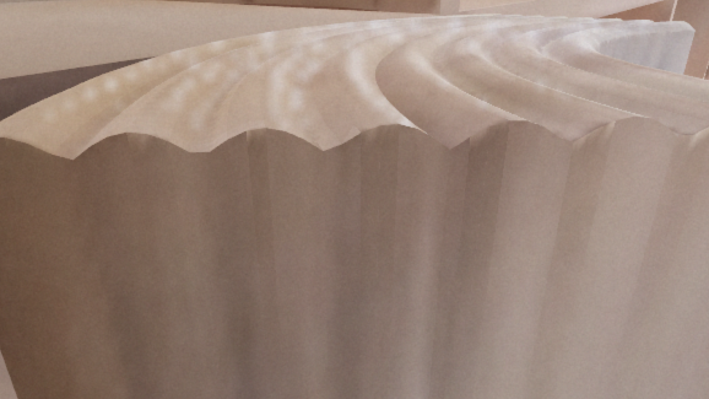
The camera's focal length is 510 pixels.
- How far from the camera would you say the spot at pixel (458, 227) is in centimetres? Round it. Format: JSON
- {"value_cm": 3}
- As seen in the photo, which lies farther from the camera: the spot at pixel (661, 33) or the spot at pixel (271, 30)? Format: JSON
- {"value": "spot at pixel (271, 30)"}
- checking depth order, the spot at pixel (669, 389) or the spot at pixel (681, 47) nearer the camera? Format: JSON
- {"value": "spot at pixel (669, 389)"}
